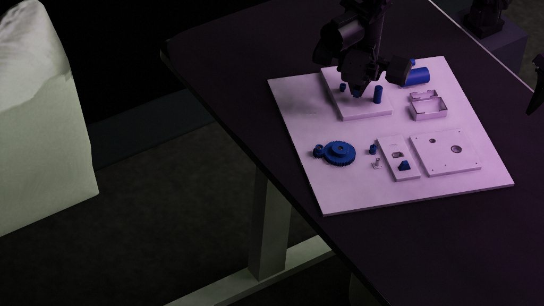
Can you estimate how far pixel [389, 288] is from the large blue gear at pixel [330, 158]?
~0.32m
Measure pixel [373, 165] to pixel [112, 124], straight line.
~1.41m
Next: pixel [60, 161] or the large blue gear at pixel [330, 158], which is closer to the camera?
the large blue gear at pixel [330, 158]
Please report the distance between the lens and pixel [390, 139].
~2.71m
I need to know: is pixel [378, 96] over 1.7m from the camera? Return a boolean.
true
